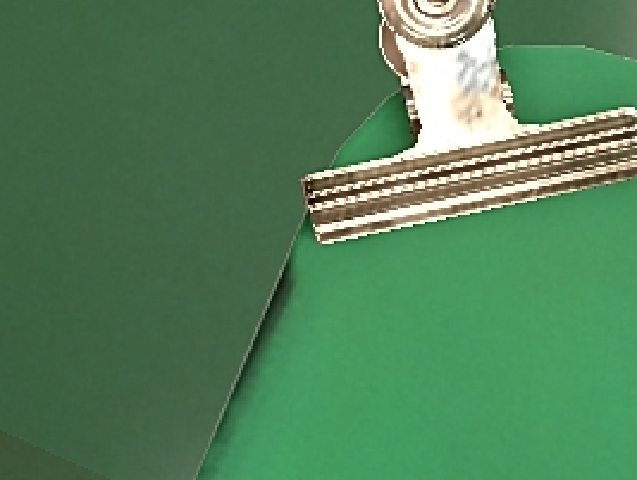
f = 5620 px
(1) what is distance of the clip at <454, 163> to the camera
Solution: It's 1.26 m away.
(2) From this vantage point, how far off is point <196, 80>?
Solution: 2.11 m from the camera.
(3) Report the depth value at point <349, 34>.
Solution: 2.11 m or so.
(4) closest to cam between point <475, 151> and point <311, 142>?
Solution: Point <475, 151> is nearer the lens.
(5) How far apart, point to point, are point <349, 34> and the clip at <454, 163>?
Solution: Around 0.85 m.
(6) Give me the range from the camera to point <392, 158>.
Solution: The camera is 1.26 m from point <392, 158>.
